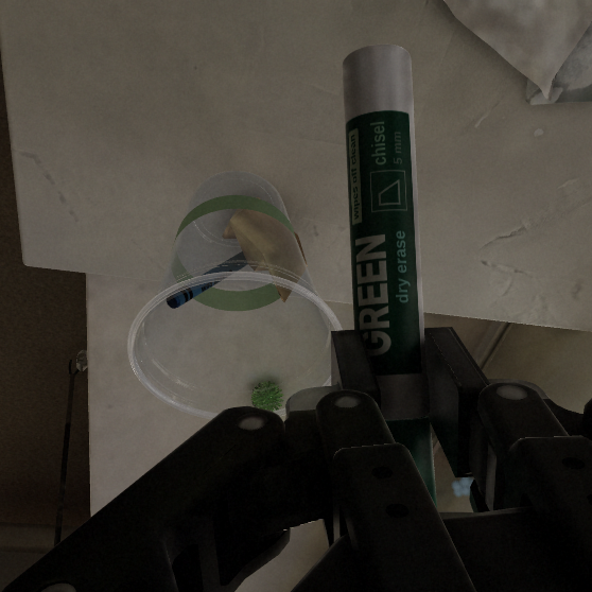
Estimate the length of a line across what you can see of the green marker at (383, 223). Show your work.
Physical size ~ 9.1 cm
Endpoints: (374, 44), (394, 420)
Size in pixels = sqrt((394 - 374)**2 + (420 - 44)**2) = 377 px
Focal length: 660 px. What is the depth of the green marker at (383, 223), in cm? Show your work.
Distance from the camera = focal length * physical size / size in pixels = 660 * 9.1 / 377 = 15.9 cm
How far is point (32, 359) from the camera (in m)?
2.010
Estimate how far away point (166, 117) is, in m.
0.325
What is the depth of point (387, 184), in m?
0.159
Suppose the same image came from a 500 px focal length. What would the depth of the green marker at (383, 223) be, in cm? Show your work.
Distance from the camera = focal length * physical size / size in pixels = 500 * 9.1 / 377 = 12.1 cm
